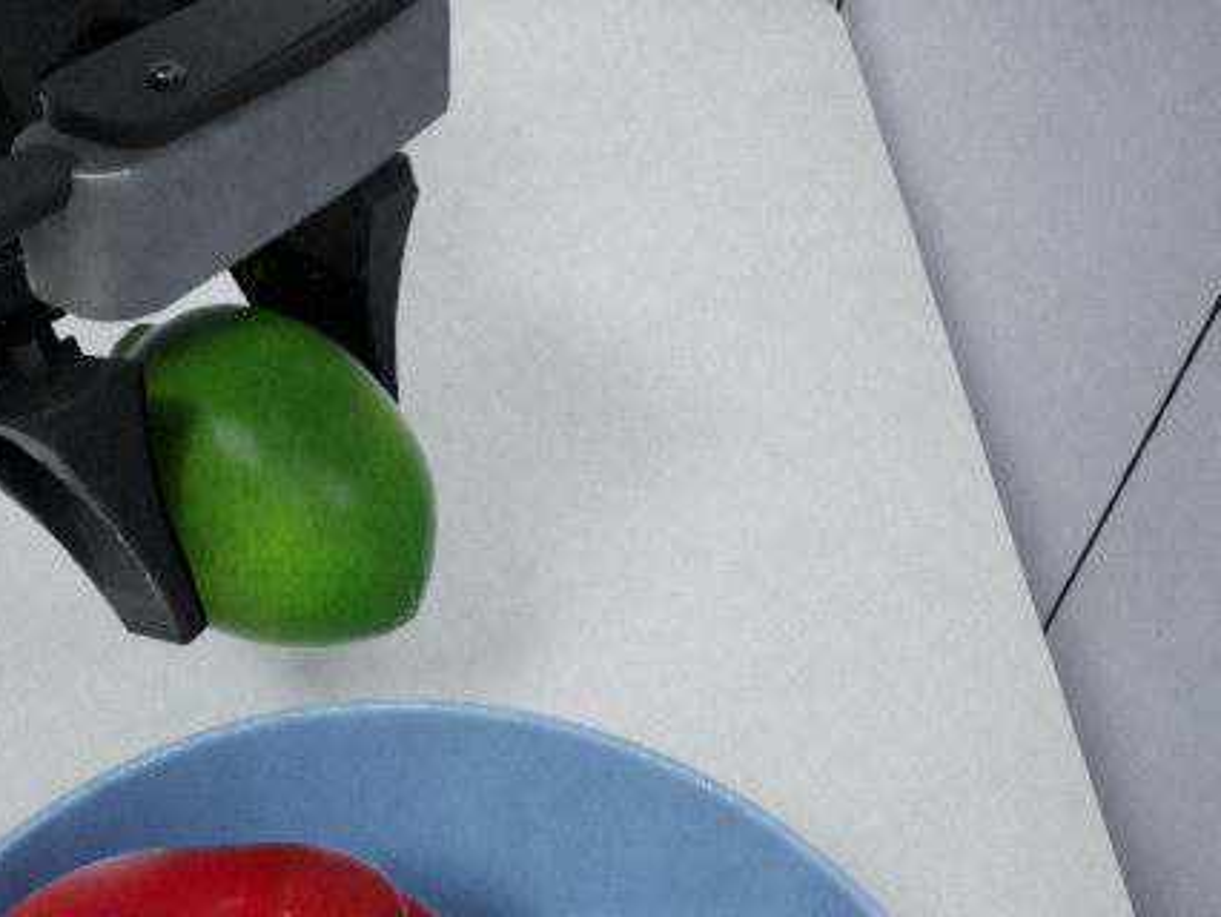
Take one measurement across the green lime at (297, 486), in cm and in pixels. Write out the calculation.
True span ≈ 7.8 cm
Edges: (230, 304), (356, 644)
Span in the image = √((356 - 230)² + (644 - 304)²) = 363 px
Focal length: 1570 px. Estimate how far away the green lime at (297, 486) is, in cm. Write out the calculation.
Distance = focal length · true span / span in the image = 1570 · 7.8 / 363 = 33.7 cm
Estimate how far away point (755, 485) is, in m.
0.51
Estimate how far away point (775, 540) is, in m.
0.49
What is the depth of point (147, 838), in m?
0.30
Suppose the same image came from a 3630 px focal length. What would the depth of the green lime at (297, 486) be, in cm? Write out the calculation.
Distance = focal length · true span / span in the image = 3630 · 7.8 / 363 = 78.0 cm
